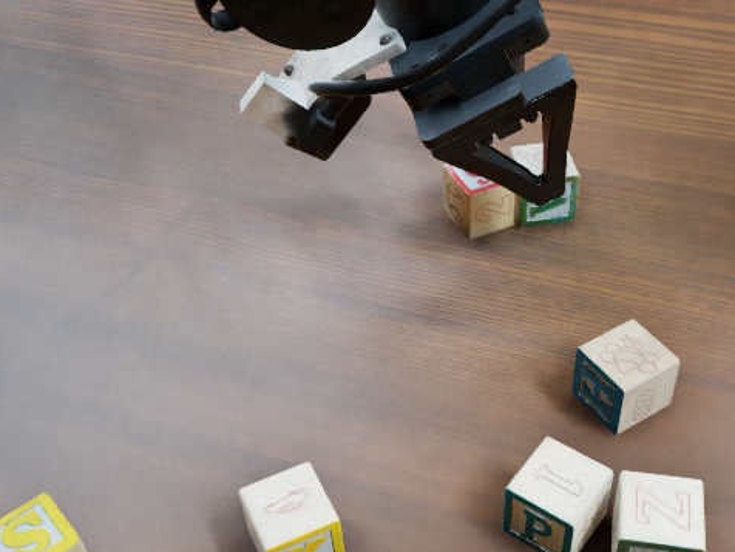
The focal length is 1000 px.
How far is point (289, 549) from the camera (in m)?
0.36
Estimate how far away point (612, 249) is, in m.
0.50
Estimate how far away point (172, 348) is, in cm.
47.4
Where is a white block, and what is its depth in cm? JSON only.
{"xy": [567, 494], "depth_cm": 36.7}
